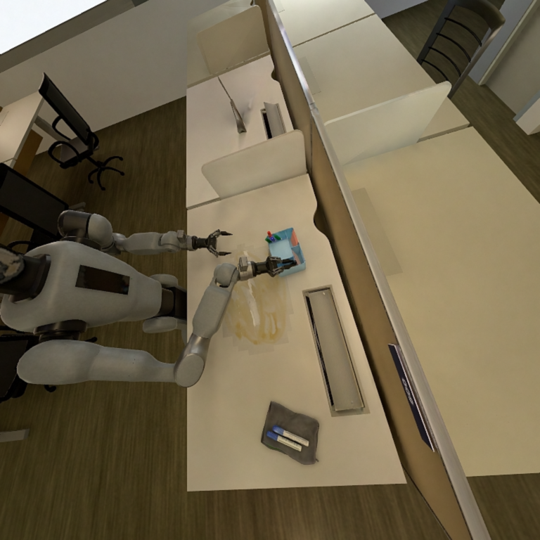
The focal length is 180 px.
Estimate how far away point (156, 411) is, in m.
1.63
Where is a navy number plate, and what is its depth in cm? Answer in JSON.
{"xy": [403, 375], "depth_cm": 46.8}
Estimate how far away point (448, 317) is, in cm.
73.4
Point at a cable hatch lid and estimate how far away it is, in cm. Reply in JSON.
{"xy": [322, 304], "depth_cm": 84.0}
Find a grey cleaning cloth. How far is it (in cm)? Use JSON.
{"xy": [283, 417], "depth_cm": 73.1}
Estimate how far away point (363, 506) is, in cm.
116.0
